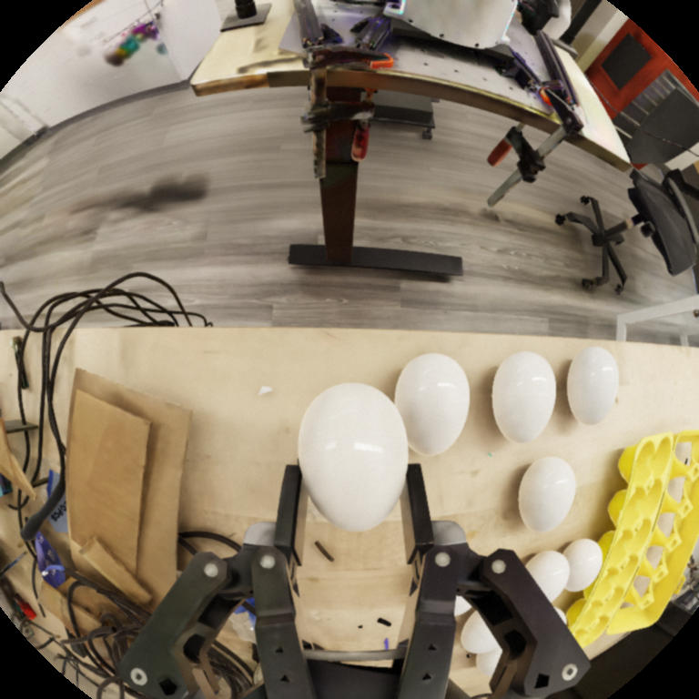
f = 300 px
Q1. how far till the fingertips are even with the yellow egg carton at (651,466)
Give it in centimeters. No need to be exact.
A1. 2

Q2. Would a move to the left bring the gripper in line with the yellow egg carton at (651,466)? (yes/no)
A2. No

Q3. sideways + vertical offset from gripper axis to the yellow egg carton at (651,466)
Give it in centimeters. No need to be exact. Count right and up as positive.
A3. 33, -10

